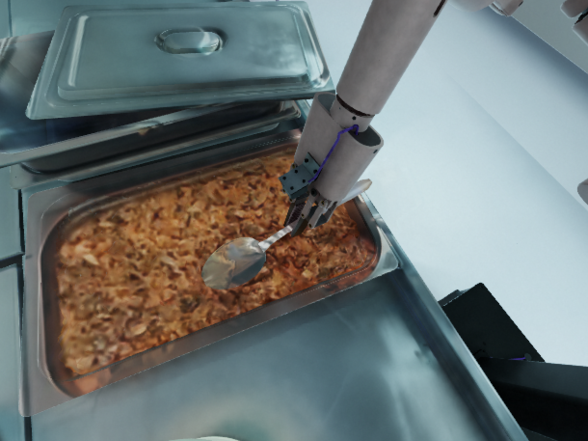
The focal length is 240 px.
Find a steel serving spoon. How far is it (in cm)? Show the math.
Pixel: (251, 260)
Edges: (244, 237), (260, 270)
Span in the image = sqrt((260 - 244)^2 + (270 - 237)^2) = 37 px
Real span: about 6.0 cm
Distance = focal length * real span / span in the image = 240 * 6.0 / 37 = 38.9 cm
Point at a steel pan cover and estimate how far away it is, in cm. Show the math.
Pixel: (273, 66)
Edges: (43, 63), (319, 42)
Span in the image = sqrt((319 - 43)^2 + (63 - 42)^2) = 277 px
Real span: about 51.0 cm
Distance = focal length * real span / span in the image = 240 * 51.0 / 277 = 44.2 cm
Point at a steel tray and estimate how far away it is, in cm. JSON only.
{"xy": [20, 178], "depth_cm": 41.8}
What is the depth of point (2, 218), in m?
0.45
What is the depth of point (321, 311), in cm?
42.0
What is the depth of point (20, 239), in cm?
43.8
